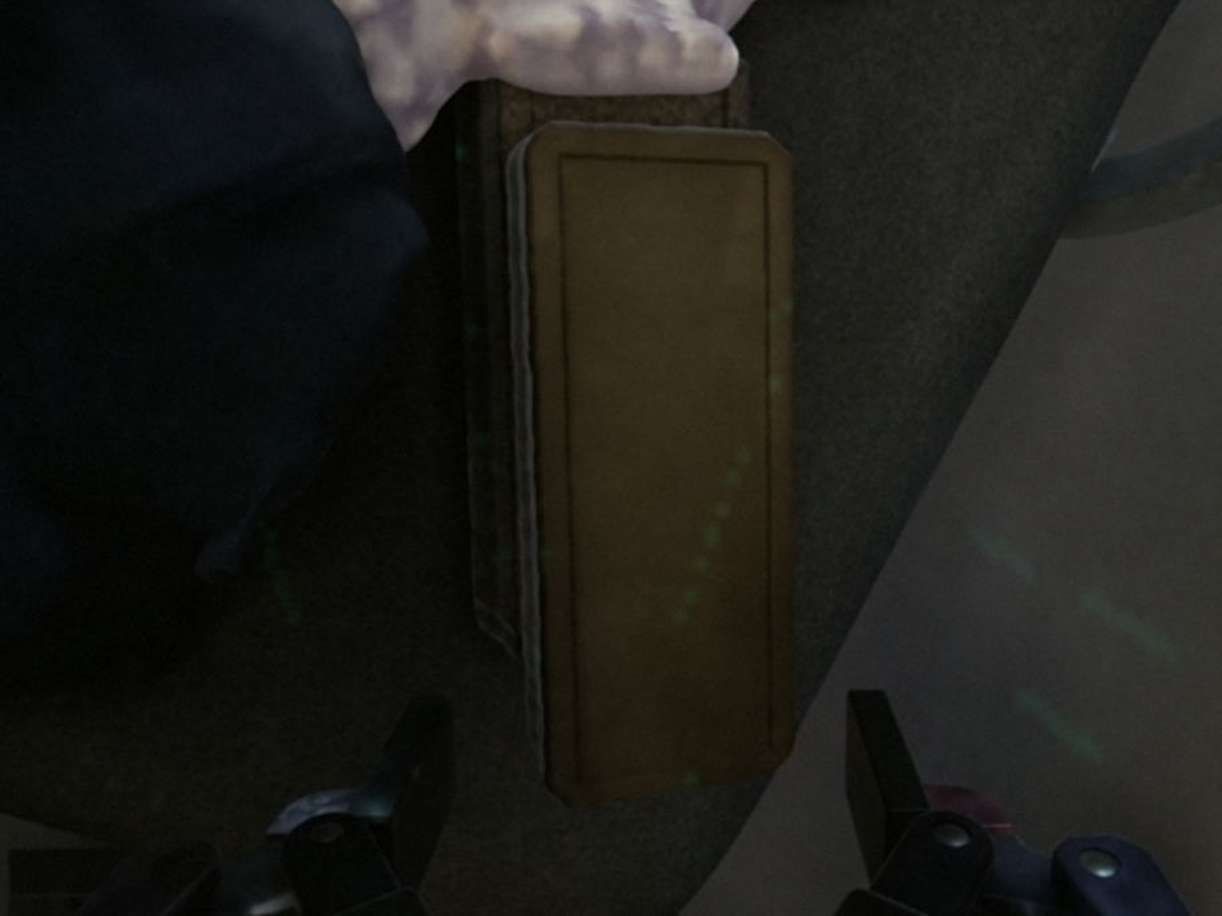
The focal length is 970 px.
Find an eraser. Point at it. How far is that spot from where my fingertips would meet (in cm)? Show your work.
Where the fingertips would meet: at (651, 715), depth ≈ 19.3 cm
Eraser: at (693, 583), depth ≈ 18.6 cm
Forward = object depth - fingertip depth = 18.6 - 19.3 = -0.7 cm
Right of the fingertips ≈ 0.8 cm
Down from the fingertips ≈ -2.8 cm
Total distance = sqrt(forward^2 + right^2 + down^2) = sqrt((-0.7)^2 + 0.8^2 + (-2.8)^2) = 3.0 cm
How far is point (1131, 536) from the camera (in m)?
0.490
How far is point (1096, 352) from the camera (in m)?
0.521
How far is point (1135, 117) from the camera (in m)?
0.510
